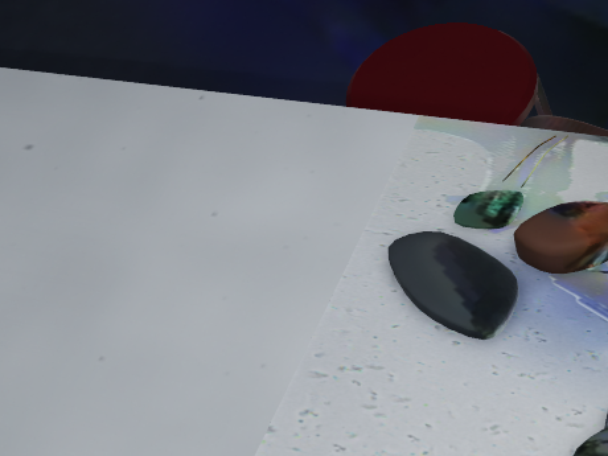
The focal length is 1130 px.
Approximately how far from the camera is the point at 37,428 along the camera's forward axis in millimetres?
1113

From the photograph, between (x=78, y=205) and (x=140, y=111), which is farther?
(x=140, y=111)

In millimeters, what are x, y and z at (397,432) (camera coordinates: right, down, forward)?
(83, 182, 1004)

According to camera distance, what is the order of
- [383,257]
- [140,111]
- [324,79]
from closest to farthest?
[383,257], [140,111], [324,79]

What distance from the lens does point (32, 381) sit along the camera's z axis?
1.155 m

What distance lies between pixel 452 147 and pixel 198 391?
1.251 ft

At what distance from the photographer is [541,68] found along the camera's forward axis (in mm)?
2388

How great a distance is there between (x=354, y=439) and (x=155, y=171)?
1.488 ft

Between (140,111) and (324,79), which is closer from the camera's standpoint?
(140,111)

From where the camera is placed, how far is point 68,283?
123.4 cm

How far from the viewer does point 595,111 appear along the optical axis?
88.98 inches

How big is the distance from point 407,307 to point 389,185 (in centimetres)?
17.0

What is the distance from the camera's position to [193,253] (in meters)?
1.218

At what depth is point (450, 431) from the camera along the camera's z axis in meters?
0.990

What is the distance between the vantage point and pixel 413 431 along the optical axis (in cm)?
100.0

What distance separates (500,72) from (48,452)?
941mm

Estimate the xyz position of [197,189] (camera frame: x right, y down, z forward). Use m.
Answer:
(-0.116, -0.042, 1.283)

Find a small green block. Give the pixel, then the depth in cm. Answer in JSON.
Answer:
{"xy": [483, 209], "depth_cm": 114.9}
